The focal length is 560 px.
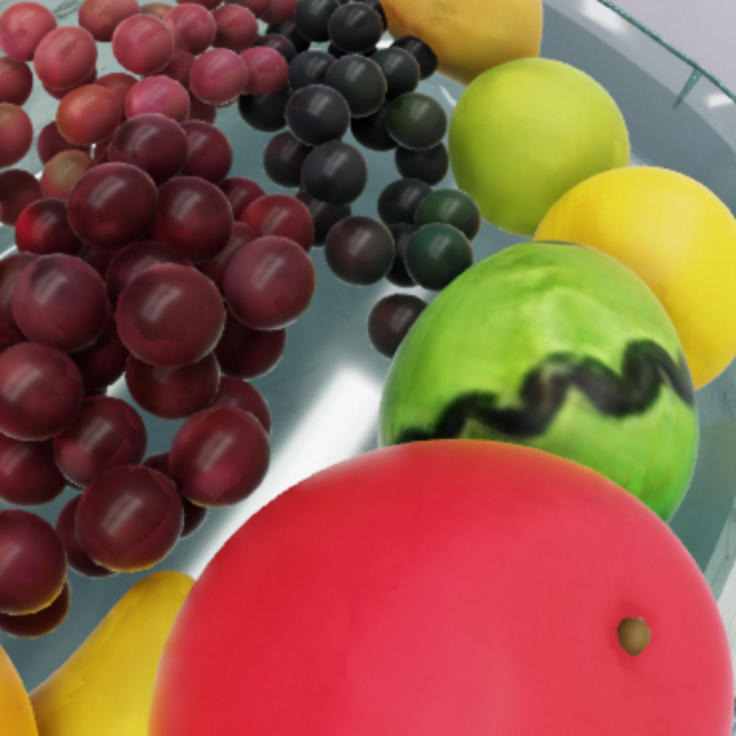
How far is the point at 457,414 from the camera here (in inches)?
3.95

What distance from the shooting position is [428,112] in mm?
152

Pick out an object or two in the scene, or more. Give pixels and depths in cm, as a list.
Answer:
- dark red grapes (89, 307): 9.0 cm
- black grapes (361, 248): 13.0 cm
- pink grapes (161, 39): 12.6 cm
- yellow-orange fruit (495, 2): 15.6 cm

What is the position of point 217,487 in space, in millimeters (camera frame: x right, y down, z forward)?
(-26, 21, 93)

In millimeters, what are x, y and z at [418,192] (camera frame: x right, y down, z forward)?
(16, -53, 164)

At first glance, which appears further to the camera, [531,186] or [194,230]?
[531,186]

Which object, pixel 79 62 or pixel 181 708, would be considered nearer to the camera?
pixel 181 708

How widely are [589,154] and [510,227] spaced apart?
3.8cm

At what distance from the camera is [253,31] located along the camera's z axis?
0.160m

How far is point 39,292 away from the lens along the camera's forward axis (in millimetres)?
84

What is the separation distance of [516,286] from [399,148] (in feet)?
0.270

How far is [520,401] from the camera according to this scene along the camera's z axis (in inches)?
3.75

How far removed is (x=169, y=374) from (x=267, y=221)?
0.043 m

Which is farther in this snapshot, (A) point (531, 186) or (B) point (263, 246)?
(A) point (531, 186)

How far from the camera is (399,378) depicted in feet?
0.380

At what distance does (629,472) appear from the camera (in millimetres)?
90

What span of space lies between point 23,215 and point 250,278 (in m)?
0.062

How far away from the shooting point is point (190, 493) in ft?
0.308
